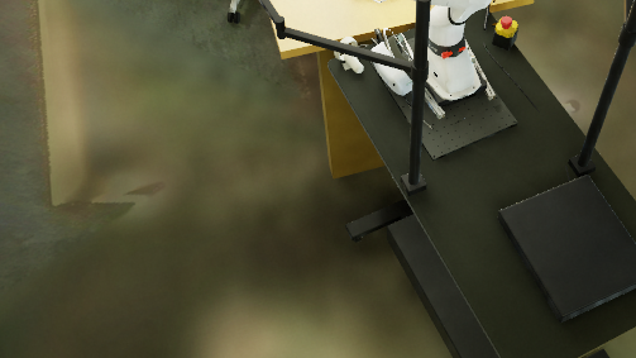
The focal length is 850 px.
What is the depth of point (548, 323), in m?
2.253
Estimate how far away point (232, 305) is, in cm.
334.5
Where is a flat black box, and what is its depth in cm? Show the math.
Location: (565, 261)
Edge pixels: (544, 192), (609, 300)
Span in pixels = sqrt((609 - 544)^2 + (300 - 192)^2) = 126 px
Real span ≈ 35.3 cm
Distance from the camera = focal length * real span / span in pixels = 850 * 35.3 / 126 = 238.1 cm
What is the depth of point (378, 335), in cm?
328.0
